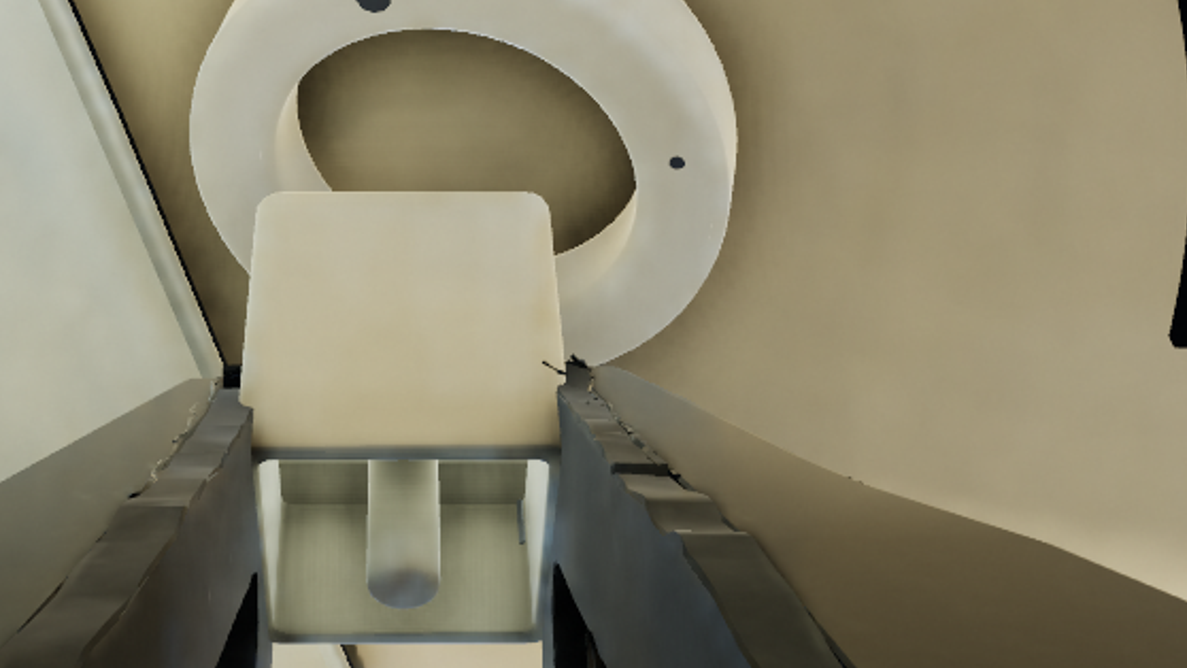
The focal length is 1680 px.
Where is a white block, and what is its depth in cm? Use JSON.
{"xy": [349, 375], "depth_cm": 9.4}
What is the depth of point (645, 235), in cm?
11.7
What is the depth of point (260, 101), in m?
0.117
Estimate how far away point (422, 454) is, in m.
0.091
